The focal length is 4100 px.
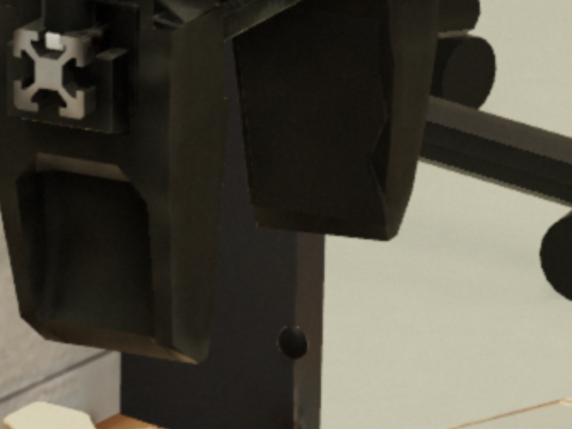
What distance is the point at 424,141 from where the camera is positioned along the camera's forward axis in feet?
8.043

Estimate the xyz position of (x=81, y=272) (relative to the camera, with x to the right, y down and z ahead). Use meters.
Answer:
(-0.027, 0.008, 0.532)

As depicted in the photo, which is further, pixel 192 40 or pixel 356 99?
pixel 356 99

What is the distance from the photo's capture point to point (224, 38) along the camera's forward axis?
53.9cm

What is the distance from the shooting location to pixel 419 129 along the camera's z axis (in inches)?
22.98

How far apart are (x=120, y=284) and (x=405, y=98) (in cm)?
6.6

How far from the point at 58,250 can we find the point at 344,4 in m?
0.063

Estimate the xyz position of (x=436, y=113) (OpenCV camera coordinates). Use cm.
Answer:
(9.0, -6.0, 245.3)

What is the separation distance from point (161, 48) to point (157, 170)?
16 mm

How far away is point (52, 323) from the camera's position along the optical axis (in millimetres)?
535

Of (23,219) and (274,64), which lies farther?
(274,64)

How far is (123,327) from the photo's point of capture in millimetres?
530

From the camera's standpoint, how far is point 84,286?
0.532 metres

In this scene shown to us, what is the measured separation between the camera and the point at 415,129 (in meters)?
0.583

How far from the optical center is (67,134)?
517 millimetres

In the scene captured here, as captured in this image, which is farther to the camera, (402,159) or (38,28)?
(402,159)

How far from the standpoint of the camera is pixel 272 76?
579mm

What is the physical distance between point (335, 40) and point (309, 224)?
0.029 m

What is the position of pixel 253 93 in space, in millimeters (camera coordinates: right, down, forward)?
(-5, -17, 581)

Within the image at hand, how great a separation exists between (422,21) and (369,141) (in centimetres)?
1.9
